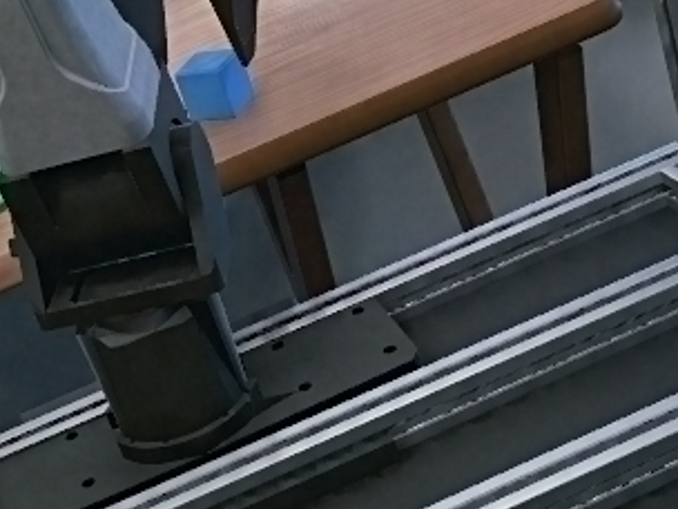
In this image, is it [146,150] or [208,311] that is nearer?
[146,150]

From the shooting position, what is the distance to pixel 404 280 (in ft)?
2.34

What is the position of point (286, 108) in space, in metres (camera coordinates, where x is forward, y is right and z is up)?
(0.834, -0.028, 0.079)

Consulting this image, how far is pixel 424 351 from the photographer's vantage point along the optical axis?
2.289ft

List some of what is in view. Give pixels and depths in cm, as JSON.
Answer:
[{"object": "blue block", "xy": [204, 85], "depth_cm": 83.7}]

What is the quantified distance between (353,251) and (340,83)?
39.7cm

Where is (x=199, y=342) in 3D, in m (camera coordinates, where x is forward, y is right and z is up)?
(0.629, -0.057, -0.036)

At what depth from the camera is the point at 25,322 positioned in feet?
3.80

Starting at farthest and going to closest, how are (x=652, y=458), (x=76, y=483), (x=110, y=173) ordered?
(x=76, y=483), (x=110, y=173), (x=652, y=458)

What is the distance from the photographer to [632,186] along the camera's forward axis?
2.413ft

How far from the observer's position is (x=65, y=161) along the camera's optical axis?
0.60 m

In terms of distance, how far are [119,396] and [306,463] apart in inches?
3.23

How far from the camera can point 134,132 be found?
0.59 m

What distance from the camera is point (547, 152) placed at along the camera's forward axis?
3.108 feet

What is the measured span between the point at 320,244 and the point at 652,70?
0.47 m

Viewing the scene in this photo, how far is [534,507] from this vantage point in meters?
0.56

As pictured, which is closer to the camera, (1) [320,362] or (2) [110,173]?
(2) [110,173]

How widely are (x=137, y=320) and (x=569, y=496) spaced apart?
7.20 inches
